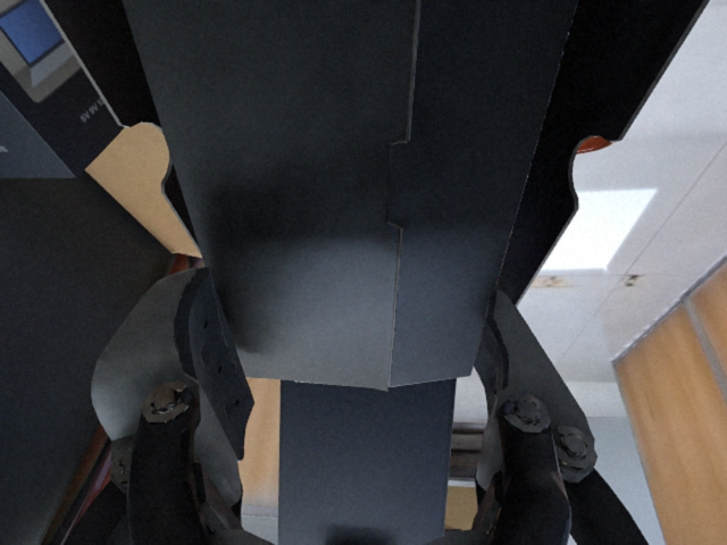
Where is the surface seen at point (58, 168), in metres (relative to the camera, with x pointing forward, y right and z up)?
(0.169, -0.130, 0.044)

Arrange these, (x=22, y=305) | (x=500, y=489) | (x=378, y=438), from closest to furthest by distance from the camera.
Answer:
(x=500, y=489), (x=378, y=438), (x=22, y=305)

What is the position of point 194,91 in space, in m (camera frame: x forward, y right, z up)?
(0.085, -0.036, 0.039)

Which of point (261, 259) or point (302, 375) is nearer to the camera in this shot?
point (261, 259)

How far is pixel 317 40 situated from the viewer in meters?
0.076

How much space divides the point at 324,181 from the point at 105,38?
0.057m

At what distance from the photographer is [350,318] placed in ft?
0.406

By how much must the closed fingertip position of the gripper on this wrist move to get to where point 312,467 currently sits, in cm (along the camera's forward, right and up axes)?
(9.0, -2.7, -10.2)

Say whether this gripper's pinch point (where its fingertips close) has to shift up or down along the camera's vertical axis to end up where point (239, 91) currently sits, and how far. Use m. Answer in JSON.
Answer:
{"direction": "up", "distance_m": 0.044}

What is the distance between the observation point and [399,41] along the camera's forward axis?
75 millimetres

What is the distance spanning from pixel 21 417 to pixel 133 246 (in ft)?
0.452

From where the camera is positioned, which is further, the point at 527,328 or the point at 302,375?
the point at 302,375

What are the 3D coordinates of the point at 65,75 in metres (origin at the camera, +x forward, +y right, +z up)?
(0.159, -0.120, 0.079)

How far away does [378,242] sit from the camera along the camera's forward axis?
4.10 inches

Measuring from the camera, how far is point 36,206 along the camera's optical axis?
0.254 metres

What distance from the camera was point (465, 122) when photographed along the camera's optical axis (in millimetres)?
87

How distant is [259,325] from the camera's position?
130 mm

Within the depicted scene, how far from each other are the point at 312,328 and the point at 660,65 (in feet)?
0.351

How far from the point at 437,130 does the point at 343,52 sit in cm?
2.5

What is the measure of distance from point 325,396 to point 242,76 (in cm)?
17.1

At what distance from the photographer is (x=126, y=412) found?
8.2 cm

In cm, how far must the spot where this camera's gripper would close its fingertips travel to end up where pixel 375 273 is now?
2.1

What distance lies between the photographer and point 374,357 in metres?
0.134

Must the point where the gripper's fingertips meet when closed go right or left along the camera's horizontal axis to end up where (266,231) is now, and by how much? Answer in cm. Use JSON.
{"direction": "left", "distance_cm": 2.4}

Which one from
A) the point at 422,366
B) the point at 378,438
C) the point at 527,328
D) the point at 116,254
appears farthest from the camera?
the point at 116,254
